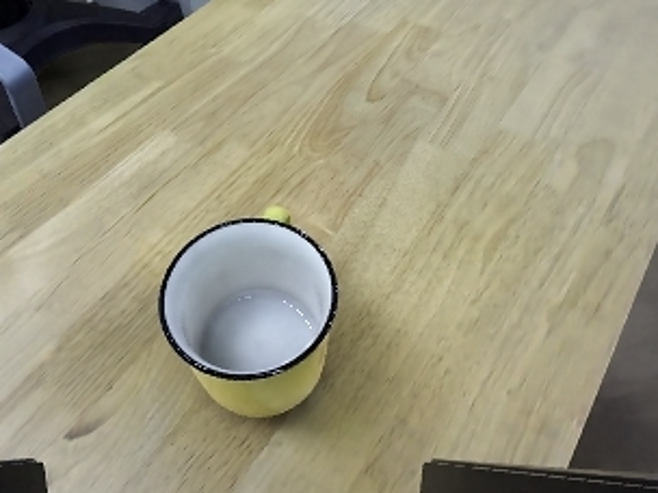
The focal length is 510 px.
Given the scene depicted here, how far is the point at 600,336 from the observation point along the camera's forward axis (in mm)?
362

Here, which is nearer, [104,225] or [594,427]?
[104,225]

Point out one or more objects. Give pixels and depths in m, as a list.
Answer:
- yellow cup [273, 280]: 0.342 m

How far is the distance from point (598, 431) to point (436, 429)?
838 millimetres

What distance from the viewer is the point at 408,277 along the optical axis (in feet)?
1.25

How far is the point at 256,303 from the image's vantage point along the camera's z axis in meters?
0.35

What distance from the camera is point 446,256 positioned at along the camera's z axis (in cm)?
39.2

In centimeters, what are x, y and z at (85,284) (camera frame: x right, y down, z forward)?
(-18.5, 2.9, 36.7)

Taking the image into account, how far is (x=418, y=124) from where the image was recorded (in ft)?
1.54

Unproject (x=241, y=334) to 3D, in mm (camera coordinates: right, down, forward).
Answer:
(-60, 57, 339)

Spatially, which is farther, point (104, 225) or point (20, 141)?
point (20, 141)

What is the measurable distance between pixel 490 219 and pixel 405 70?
192mm

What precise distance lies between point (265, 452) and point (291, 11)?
47.8cm

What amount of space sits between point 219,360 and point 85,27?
4.511 ft

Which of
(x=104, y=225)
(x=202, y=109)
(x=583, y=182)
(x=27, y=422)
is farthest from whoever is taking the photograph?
(x=202, y=109)

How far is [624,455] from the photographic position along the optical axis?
1009 millimetres

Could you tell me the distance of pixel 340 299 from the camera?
36.9cm

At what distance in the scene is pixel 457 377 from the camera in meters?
0.34
